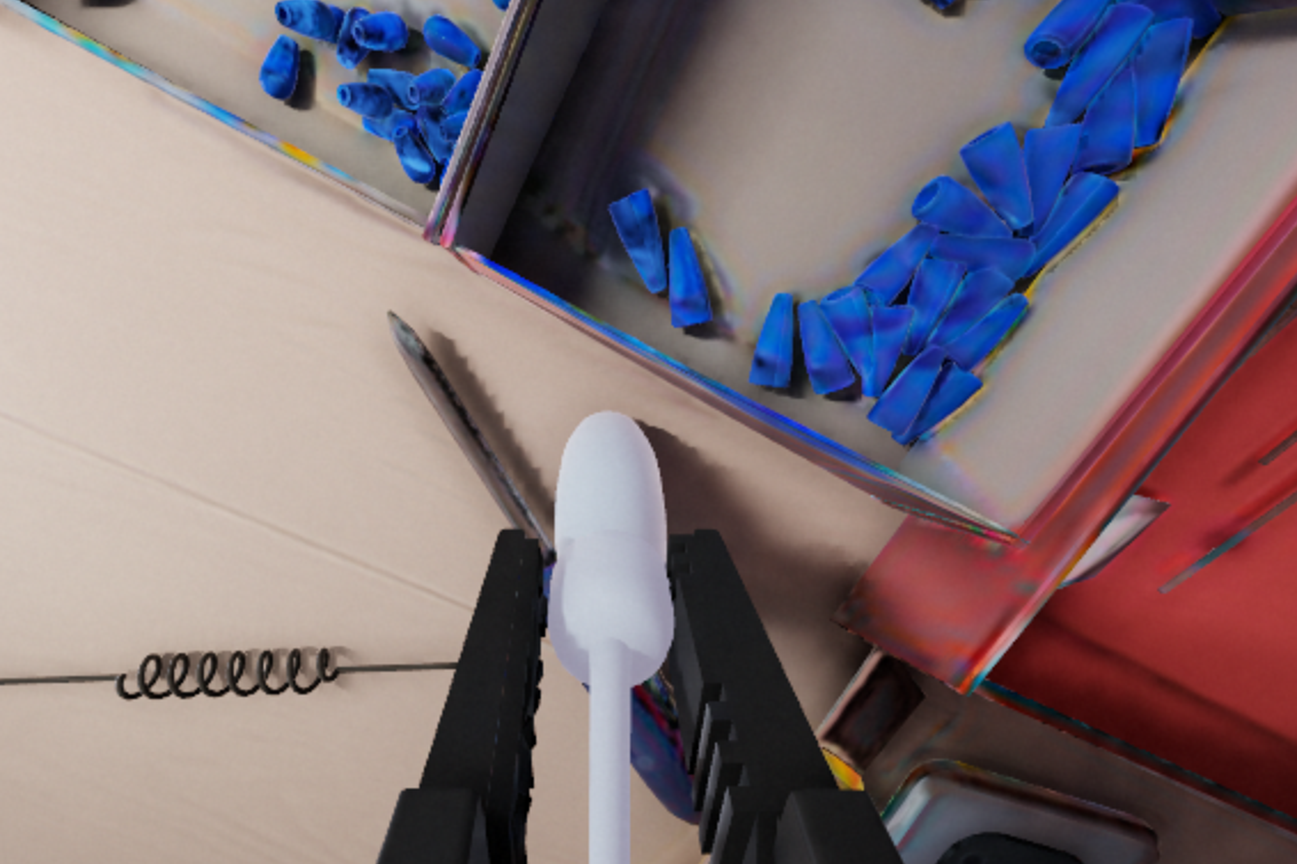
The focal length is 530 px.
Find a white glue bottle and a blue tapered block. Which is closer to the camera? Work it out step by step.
White glue bottle: at (624, 470), depth ≈ 9.1 cm
Blue tapered block: at (773, 331), depth ≈ 11.4 cm
Comparison: 9.1 < 11.4
Closer: white glue bottle
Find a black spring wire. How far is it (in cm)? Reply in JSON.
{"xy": [175, 688], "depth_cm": 14.0}
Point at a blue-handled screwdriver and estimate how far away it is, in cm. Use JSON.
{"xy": [450, 415], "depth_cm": 11.7}
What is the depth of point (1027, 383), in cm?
10.8
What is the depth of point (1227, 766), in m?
0.155
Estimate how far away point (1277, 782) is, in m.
0.156
